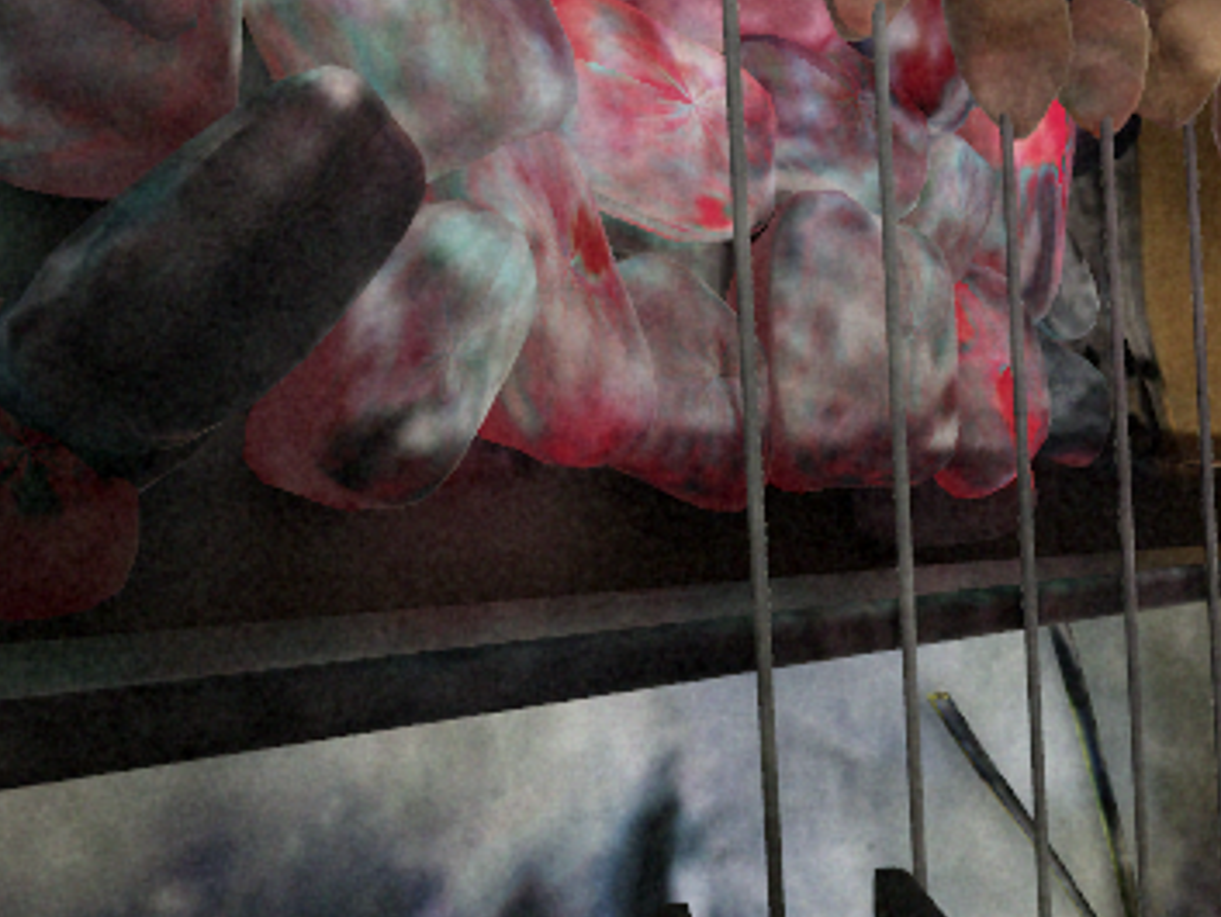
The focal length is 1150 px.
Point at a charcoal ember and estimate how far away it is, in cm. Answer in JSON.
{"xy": [558, 406], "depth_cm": 18.8}
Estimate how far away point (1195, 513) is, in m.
0.371
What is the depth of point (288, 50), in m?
0.170
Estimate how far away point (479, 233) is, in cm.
17.0
